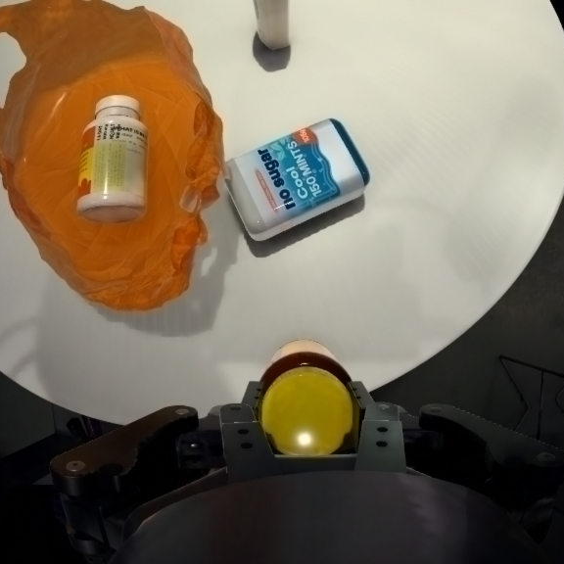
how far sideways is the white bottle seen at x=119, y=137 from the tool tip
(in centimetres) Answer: For the white bottle seen at x=119, y=137: 13.4 cm left.
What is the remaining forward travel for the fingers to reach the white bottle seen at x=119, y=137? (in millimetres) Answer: Something like 71 mm.
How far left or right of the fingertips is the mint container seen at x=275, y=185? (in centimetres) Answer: Best guess: 1.9 cm left.
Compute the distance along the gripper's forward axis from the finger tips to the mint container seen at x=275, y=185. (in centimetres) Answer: 7.5 cm forward.
